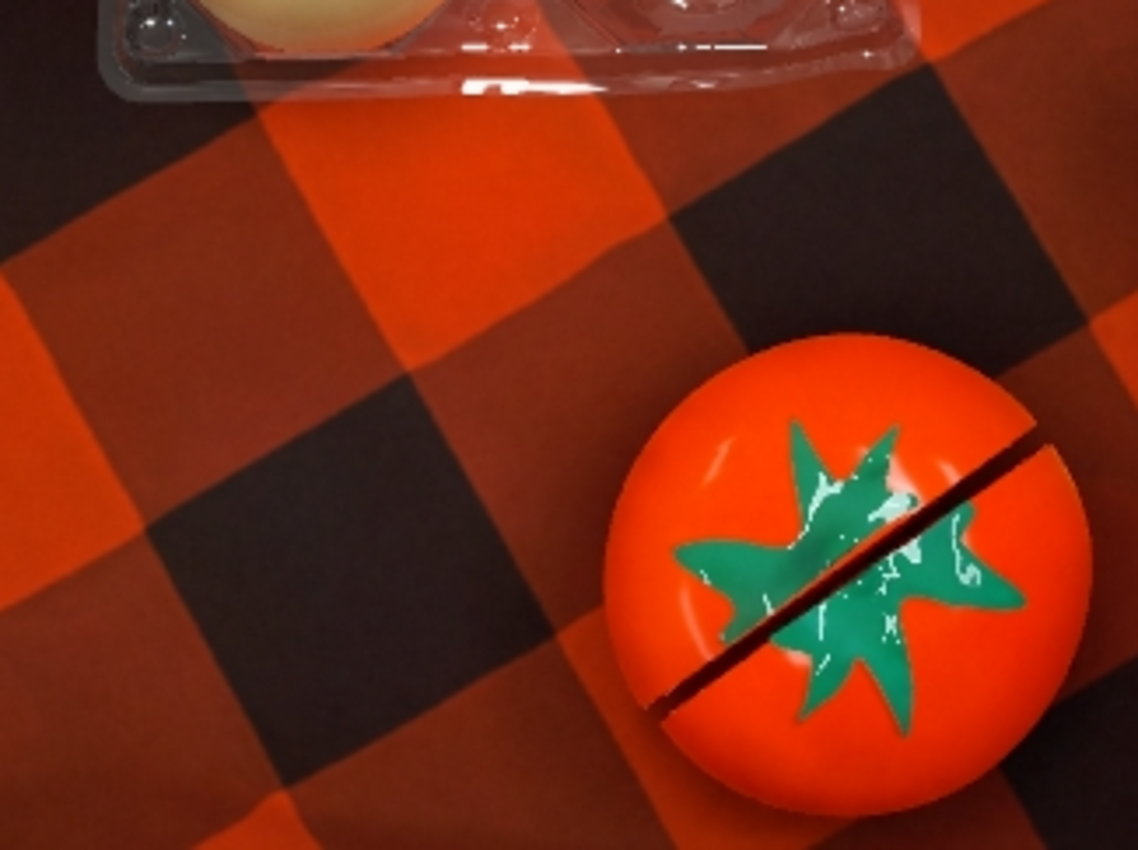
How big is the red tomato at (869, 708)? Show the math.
Actual span ~ 5.2 cm
Endpoints: (746, 797), (1091, 550)
Apparent span = sqrt((1091 - 746)**2 + (797 - 550)**2) = 424 px
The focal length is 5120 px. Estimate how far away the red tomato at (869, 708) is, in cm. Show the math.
Depth = focal length * actual span / apparent span = 5120 * 5.2 / 424 = 62.8 cm
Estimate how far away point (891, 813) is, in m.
0.658
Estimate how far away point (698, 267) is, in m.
0.678
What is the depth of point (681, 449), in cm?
63.2
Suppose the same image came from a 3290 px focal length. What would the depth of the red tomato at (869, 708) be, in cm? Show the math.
Depth = focal length * actual span / apparent span = 3290 * 5.2 / 424 = 40.3 cm
